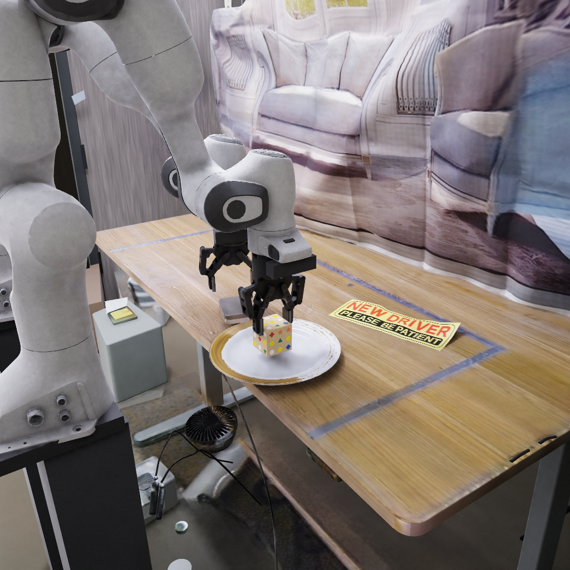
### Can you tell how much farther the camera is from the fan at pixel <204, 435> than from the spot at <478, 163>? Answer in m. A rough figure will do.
0.9

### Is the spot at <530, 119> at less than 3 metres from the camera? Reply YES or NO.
YES

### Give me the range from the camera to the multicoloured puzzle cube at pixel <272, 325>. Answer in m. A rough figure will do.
1.1

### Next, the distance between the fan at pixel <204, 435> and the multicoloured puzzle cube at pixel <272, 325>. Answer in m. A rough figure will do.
1.2

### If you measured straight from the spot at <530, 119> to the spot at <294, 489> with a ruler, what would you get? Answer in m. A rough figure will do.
1.4

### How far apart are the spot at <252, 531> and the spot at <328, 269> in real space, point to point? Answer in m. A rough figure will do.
0.9

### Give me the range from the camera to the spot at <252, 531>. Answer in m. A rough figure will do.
1.8

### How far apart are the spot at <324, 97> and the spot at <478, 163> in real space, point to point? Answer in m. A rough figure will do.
0.6

